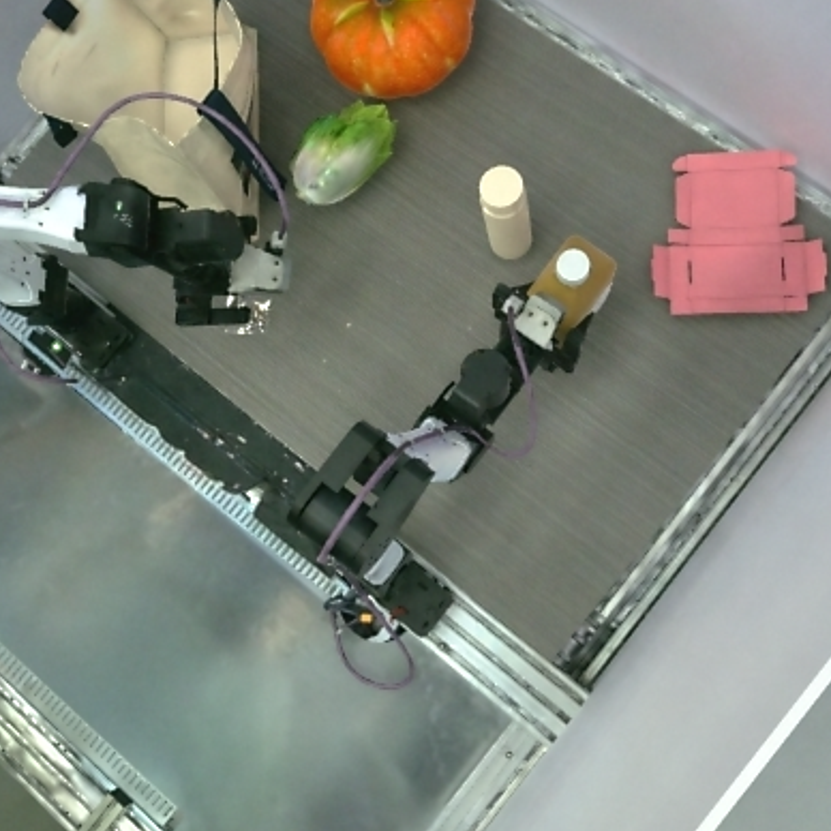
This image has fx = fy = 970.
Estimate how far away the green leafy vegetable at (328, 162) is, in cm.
135.8
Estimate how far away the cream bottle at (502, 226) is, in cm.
130.1
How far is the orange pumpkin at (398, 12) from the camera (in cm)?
136.0
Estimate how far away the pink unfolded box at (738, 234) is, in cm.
137.0
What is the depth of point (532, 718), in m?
1.288
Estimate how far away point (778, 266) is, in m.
1.321
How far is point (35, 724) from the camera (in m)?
1.384
